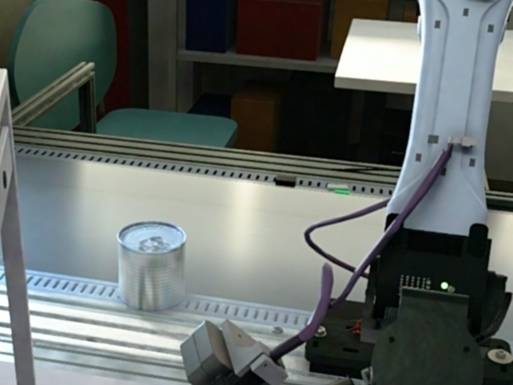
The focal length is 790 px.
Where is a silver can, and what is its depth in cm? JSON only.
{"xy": [157, 249], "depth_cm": 84.6}
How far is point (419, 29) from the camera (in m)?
0.602
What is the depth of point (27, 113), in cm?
147.2
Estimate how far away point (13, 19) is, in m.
2.144
